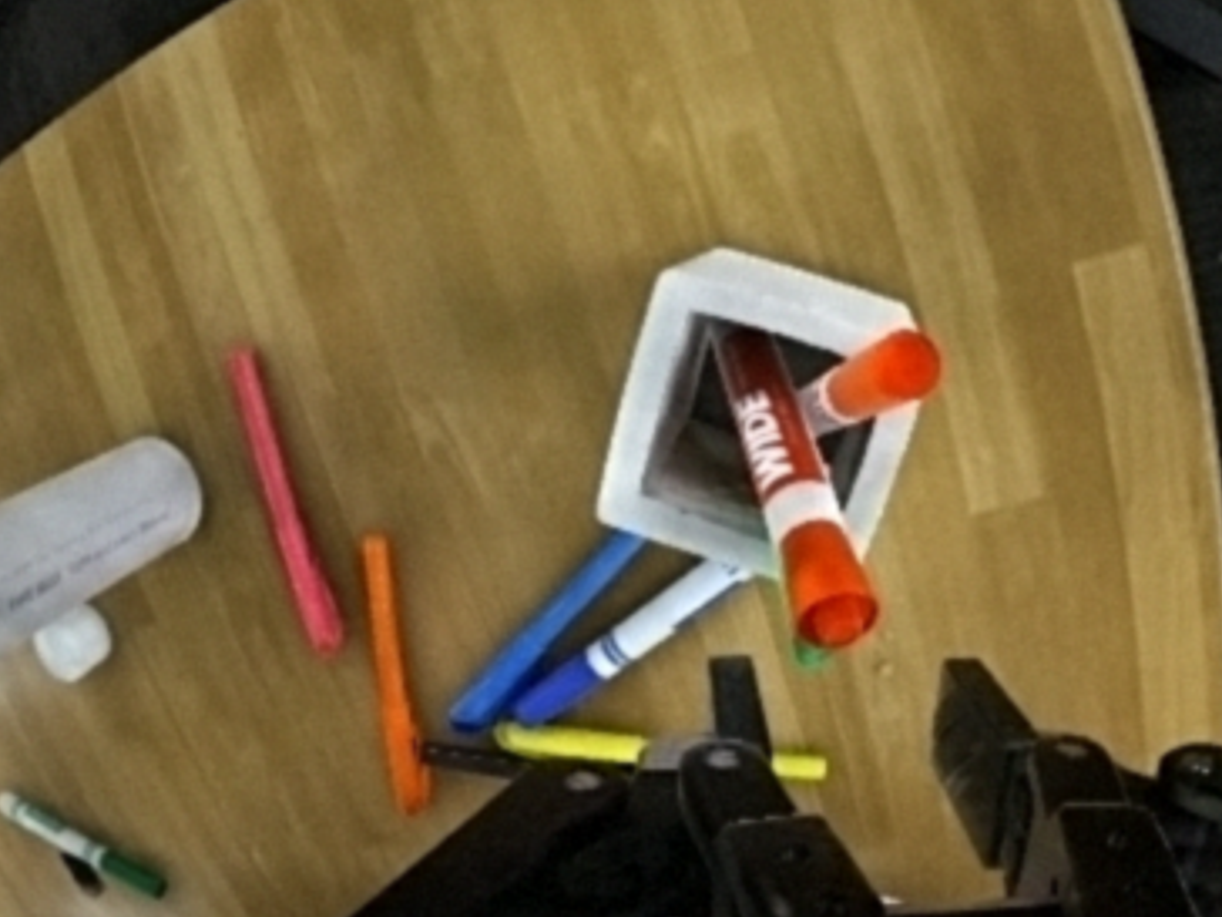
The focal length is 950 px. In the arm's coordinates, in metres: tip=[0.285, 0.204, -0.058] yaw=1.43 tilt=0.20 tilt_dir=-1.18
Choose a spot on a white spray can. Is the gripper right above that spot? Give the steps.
White spray can: at (85, 549)
Where the gripper would land: (839, 637)
Error right in the image ≈ -0.266 m
Error up in the image ≈ -0.027 m (as if seen from straight overhead; perspective puts the point's pixel above the landing spot)
Image right, in the arm's axes = (cos(yaw), sin(yaw)) = (cos(1.43), sin(1.43)) = (0.140, 0.990)
Image up, in the arm's axes = (-sin(yaw), cos(yaw)) = (-0.990, 0.140)
Move = error right × image right + error up × image up = -0.266 × (0.140, 0.990) + (-0.027) × (-0.990, 0.140) = (-0.011, -0.267) m
Goal = tip + move = (0.285, 0.204) + (-0.011, -0.267) = (0.274, -0.063) m
Distance to move = √((-0.011)² + (-0.267)²) = 0.267 m
Lined up (within 0.02 m)? 0.267 ≥ 0.02, so no
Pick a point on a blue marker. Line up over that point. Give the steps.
Blue marker: at (626, 542)
Where the gripper would land: (839, 637)
Error right in the image ≈ -0.075 m
Error up in the image ≈ -0.034 m (as if seen from straight overhead; perspective puts the point's pixel above the landing spot)
Image right, in the arm's axes = (cos(yaw), sin(yaw)) = (cos(1.43), sin(1.43)) = (0.140, 0.990)
Image up, in the arm's axes = (-sin(yaw), cos(yaw)) = (-0.990, 0.140)
Move = error right × image right + error up × image up = -0.075 × (0.140, 0.990) + (-0.034) × (-0.990, 0.140) = (0.023, -0.079) m
Goal = tip + move = (0.285, 0.204) + (0.023, -0.079) = (0.308, 0.125) m
Distance to move = √(0.023² + (-0.079)²) = 0.082 m
Already lined up (within 0.02 m)? 0.082 ≥ 0.02, so no
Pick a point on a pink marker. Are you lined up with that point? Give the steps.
Pink marker: at (253, 398)
Where the gripper would land: (839, 637)
Error right in the image ≈ -0.226 m
Error up in the image ≈ 0.014 m
Image right, in the arm's axes = (cos(yaw), sin(yaw)) = (cos(1.43), sin(1.43)) = (0.140, 0.990)
Image up, in the arm's axes = (-sin(yaw), cos(yaw)) = (-0.990, 0.140)
Move = error right × image right + error up × image up = -0.226 × (0.140, 0.990) + 0.014 × (-0.990, 0.140) = (-0.045, -0.222) m
Goal = tip + move = (0.285, 0.204) + (-0.045, -0.222) = (0.240, -0.018) m
Distance to move = √((-0.045)² + (-0.222)²) = 0.227 m
Lined up (within 0.02 m)? 0.227 ≥ 0.02, so no
